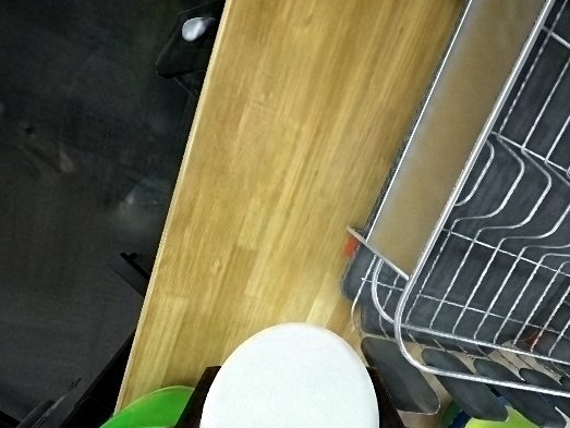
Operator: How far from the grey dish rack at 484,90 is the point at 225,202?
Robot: 20.3cm
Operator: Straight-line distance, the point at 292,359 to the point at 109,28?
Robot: 118.6cm
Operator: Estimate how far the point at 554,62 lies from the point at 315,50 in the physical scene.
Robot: 21.2cm
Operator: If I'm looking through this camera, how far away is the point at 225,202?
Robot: 21.5cm
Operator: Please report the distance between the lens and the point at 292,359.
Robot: 9.0cm
